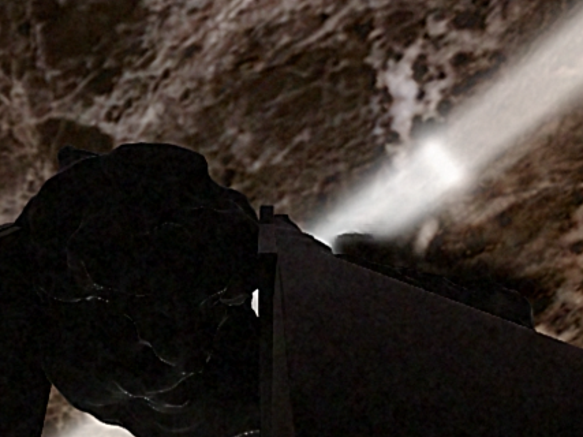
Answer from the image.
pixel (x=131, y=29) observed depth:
173mm
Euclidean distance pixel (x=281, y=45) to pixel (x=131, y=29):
33mm
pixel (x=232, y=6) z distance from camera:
172mm
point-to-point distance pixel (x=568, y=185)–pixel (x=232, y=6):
91mm
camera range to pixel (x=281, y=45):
176mm
